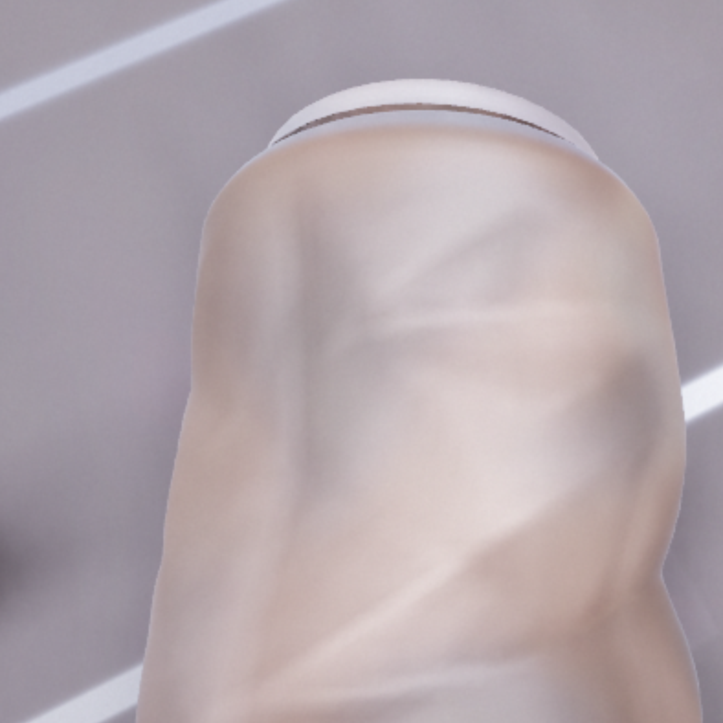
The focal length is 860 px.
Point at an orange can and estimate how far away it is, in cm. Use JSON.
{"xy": [402, 716], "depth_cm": 8.5}
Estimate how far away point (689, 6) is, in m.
0.18
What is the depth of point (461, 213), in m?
0.10
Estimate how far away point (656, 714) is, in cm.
9.8
